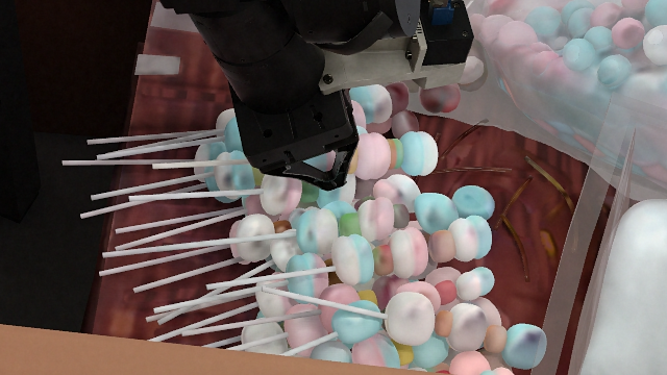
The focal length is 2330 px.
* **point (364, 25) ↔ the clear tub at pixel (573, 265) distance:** 0.21 metres
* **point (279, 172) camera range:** 1.40 metres
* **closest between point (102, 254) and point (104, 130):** point (102, 254)
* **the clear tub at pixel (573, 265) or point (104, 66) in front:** the clear tub at pixel (573, 265)
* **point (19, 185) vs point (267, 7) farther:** point (19, 185)
